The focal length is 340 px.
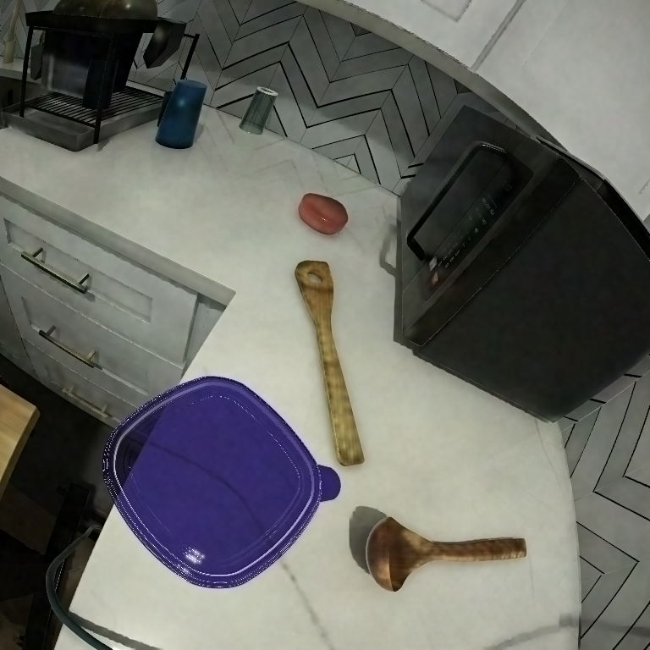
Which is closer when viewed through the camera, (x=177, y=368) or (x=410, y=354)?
(x=410, y=354)

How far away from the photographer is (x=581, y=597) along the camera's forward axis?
29.0 cm

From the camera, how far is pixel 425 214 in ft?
1.40

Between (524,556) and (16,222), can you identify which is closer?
(524,556)

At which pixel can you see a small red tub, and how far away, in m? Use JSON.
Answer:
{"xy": [313, 214], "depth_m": 0.546}

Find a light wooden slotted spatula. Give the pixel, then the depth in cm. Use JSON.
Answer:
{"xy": [314, 298], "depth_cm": 43.7}

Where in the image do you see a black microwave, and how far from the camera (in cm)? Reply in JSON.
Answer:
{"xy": [531, 300], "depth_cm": 35.7}

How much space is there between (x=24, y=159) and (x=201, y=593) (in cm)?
65.3

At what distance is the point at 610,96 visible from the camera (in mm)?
349

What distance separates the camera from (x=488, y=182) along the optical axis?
36.9 cm

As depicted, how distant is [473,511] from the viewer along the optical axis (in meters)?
0.34

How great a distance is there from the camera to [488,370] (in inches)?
17.62

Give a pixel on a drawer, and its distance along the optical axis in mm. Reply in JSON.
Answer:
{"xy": [137, 383], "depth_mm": 650}

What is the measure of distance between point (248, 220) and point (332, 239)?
15.0 cm

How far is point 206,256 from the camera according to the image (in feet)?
1.35

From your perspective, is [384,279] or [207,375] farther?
[384,279]

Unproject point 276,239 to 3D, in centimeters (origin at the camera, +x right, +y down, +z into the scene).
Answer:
(-7.4, -13.1, 50.0)

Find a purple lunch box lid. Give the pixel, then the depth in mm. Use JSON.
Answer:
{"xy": [229, 493], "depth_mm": 244}

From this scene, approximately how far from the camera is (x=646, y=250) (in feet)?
0.99

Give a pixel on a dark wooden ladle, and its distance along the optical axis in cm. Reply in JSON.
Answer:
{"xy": [393, 561], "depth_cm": 25.6}

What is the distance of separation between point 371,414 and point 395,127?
750 millimetres

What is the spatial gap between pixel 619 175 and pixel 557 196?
1.347ft

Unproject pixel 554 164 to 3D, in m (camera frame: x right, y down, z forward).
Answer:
(0.222, -0.155, 0.248)
